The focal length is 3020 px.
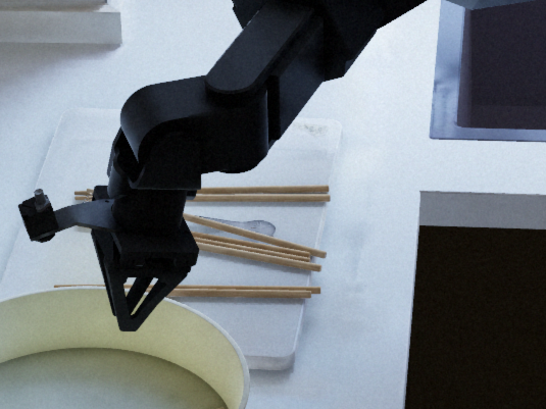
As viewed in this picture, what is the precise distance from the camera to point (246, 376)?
2.487 m

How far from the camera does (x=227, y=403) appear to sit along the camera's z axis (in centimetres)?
254.8

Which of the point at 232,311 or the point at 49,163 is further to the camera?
the point at 49,163

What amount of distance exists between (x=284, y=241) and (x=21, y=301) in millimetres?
288

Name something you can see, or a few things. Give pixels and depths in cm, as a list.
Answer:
- chopstick (239, 233): 277.5 cm

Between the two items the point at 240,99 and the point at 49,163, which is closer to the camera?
the point at 240,99

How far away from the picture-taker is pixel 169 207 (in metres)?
2.410

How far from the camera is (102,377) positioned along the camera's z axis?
2.586 m

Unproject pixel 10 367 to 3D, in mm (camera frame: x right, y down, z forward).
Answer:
(-226, 141, 2601)

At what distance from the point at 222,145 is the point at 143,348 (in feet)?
0.946

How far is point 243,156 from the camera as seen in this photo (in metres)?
2.403

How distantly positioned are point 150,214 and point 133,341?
0.234 m

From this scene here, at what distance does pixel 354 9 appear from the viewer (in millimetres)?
2523

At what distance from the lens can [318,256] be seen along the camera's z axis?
2.753m

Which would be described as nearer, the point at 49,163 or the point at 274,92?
the point at 274,92

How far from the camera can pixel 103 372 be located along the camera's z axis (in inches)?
102.04

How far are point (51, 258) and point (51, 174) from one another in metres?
0.143

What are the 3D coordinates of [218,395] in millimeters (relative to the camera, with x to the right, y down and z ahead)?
(-46, 161, 2561)
